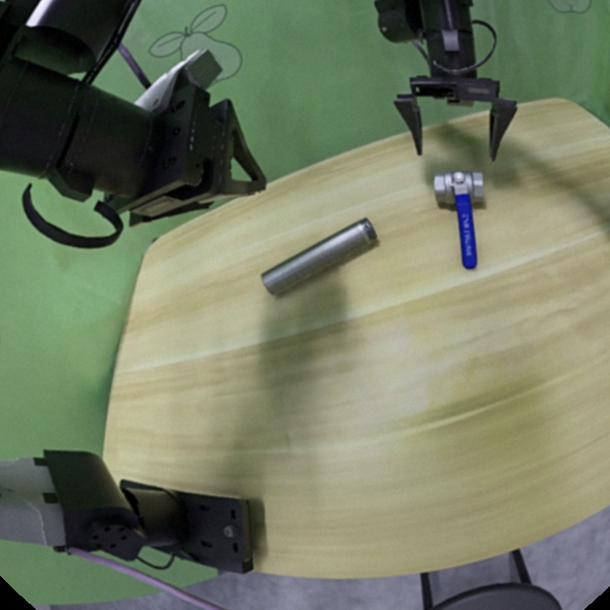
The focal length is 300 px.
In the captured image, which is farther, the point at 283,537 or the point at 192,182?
the point at 283,537

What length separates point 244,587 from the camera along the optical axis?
0.76 m

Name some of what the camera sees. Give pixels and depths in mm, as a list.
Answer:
- silver metal pipe [338, 241]: 341 mm
- silver ball valve [446, 187]: 305 mm

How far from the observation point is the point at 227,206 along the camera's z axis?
0.55 m

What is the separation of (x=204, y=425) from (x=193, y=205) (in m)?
0.26

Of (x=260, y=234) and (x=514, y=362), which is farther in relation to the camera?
(x=260, y=234)

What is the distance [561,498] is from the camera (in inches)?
5.73

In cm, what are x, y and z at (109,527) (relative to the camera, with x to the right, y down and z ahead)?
(-14.2, 16.7, 14.0)

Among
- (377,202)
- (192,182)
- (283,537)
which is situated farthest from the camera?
(377,202)

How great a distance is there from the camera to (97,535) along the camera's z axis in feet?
0.44

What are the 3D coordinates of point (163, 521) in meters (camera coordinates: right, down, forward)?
(-0.133, 0.208, 0.205)

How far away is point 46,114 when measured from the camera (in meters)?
0.07

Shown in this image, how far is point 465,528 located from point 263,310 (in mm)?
333

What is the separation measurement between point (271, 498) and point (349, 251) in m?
0.29

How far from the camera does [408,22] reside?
0.21 meters

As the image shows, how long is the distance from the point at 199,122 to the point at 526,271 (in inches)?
12.87

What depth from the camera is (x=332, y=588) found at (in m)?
0.68

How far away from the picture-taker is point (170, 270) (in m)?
0.52
